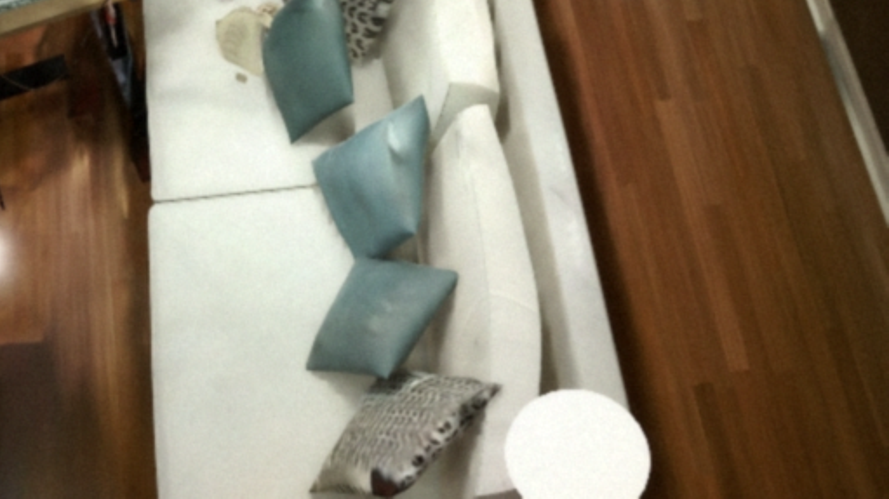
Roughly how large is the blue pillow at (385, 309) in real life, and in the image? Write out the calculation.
Real span: about 30.1 cm
Edge pixels: (351, 373), (411, 262)
Span in pixels = sqrt((411 - 351)^2 + (373 - 262)^2) = 126 px
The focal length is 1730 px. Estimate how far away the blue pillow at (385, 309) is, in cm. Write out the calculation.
Depth = focal length * real span / span in pixels = 1730 * 30.1 / 126 = 413.3 cm
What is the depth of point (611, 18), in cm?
538.5
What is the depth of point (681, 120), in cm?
515.8
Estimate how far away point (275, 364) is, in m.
4.18
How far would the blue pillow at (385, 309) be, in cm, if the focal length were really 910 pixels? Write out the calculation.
Depth = focal length * real span / span in pixels = 910 * 30.1 / 126 = 217.4 cm
